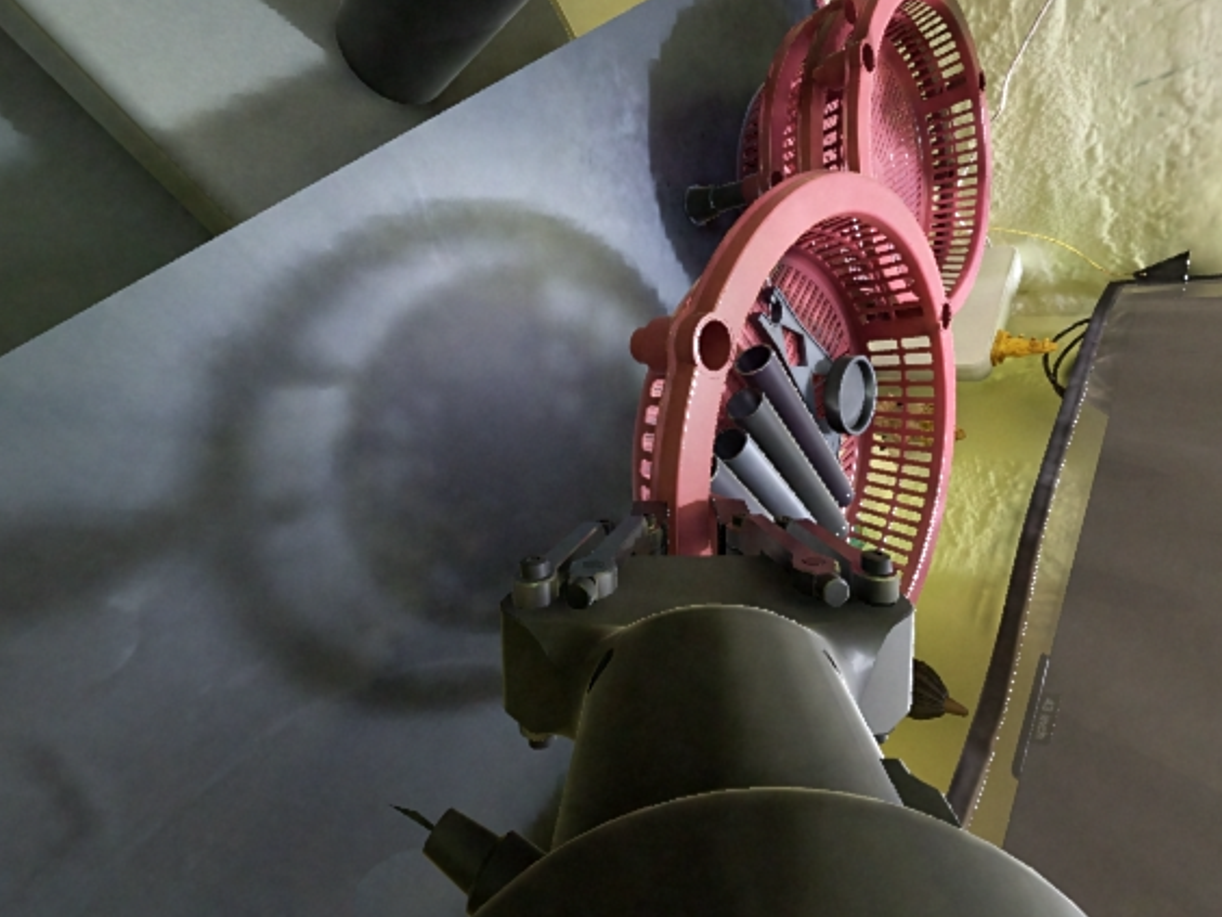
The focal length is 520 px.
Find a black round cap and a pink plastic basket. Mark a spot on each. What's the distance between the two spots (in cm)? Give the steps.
Black round cap: pixel (848, 391), depth ≈ 36.2 cm
Pink plastic basket: pixel (861, 74), depth ≈ 37.6 cm
Difference in the image plane ≈ 23.1 cm
Depth difference = 37.6 - 36.2 = 1.4 cm
Straight-line distance = sqrt(difference in the image plane^2 + depth difference^2) = sqrt(23.1^2 + 1.4^2) = 23.1 cm
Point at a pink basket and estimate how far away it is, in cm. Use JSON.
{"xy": [746, 265], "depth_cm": 21.0}
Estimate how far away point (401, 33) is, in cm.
53.1
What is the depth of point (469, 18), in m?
0.49
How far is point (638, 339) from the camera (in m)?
0.22
